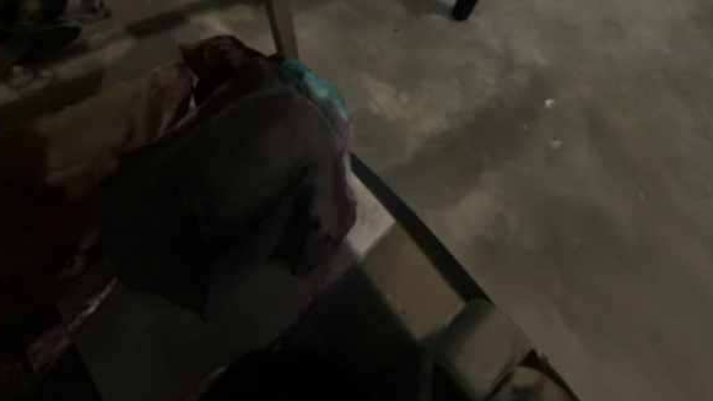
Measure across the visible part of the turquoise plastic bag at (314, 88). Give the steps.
Physical size ≈ 16.8 cm
Edge pixels: (288, 58), (348, 127)
Size in pixels = √((348 - 288)² + (127 - 58)²) = 91 px
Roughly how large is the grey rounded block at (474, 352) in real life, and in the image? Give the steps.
Physical size ≈ 15.0 cm
Edge pixels: (449, 382), (507, 316)
Size in pixels = √((507 - 449)² + (382 - 316)²) = 88 px
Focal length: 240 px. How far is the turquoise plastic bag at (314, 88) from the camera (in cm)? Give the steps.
Distance from the camera = focal length × physical size / size in pixels = 240 × 16.8 / 91 = 44.3 cm
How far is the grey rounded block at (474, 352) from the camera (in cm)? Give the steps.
Distance from the camera = focal length × physical size / size in pixels = 240 × 15.0 / 88 = 40.9 cm
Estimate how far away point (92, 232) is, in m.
0.367
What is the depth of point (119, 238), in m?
0.300
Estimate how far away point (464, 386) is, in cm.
37.8
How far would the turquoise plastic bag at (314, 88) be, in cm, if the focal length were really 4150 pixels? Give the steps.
Distance from the camera = focal length × physical size / size in pixels = 4150 × 16.8 / 91 = 766.2 cm
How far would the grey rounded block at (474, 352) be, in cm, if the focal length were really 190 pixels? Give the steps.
Distance from the camera = focal length × physical size / size in pixels = 190 × 15.0 / 88 = 32.4 cm
